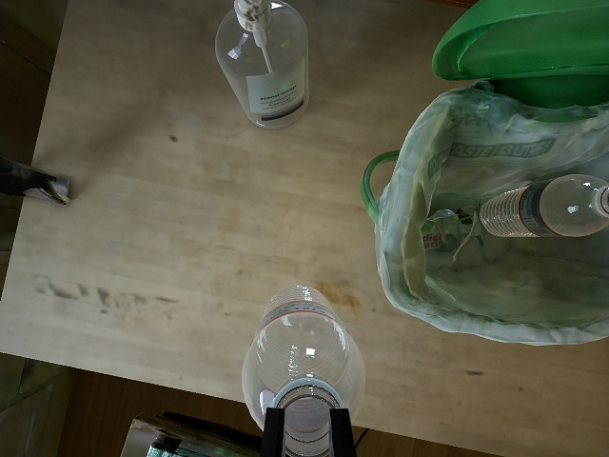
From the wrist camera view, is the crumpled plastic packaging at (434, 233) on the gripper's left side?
nope

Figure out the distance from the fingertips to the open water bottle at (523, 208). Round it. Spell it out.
thirty-six centimetres

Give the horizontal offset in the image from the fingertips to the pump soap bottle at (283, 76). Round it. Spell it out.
two centimetres to the left

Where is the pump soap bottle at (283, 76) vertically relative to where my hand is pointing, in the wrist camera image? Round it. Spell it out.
seventeen centimetres up

